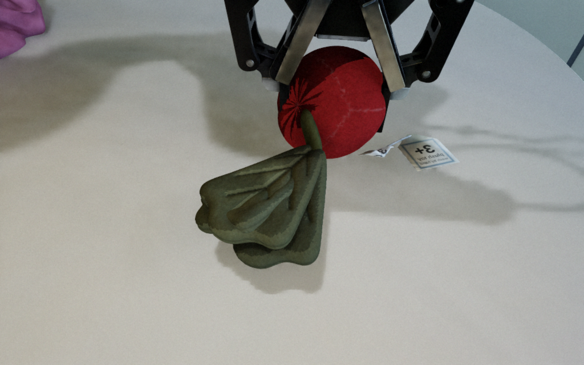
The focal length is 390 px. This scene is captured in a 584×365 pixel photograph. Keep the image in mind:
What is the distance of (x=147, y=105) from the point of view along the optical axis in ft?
1.248

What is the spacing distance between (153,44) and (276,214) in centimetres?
35.7

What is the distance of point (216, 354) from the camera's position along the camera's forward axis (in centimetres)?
21.8

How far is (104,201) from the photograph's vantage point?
0.962ft

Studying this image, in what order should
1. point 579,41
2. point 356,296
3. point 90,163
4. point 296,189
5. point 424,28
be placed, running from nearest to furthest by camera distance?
1. point 296,189
2. point 356,296
3. point 90,163
4. point 424,28
5. point 579,41

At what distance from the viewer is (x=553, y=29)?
0.798 m

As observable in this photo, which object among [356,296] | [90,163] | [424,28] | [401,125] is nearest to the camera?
[356,296]

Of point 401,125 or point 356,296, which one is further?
point 401,125

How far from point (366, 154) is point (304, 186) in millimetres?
71

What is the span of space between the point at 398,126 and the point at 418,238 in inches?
5.17

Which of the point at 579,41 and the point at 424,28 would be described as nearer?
the point at 424,28

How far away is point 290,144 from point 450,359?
169 millimetres

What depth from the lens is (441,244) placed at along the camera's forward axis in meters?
0.275

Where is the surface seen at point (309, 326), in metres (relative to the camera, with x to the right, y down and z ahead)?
(0.010, 0.086, 0.231)

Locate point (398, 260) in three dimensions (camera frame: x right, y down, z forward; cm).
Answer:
(7.3, 5.3, 26.5)

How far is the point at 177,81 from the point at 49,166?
153mm

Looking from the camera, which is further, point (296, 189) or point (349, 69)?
point (349, 69)

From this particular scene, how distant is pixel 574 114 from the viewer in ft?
1.295

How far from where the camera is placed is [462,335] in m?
0.230

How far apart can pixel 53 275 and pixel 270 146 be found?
0.188 m

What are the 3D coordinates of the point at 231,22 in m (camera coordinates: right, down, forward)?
(-0.036, -0.095, 0.230)

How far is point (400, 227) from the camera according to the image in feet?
0.936

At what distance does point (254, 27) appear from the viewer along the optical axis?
25.4cm
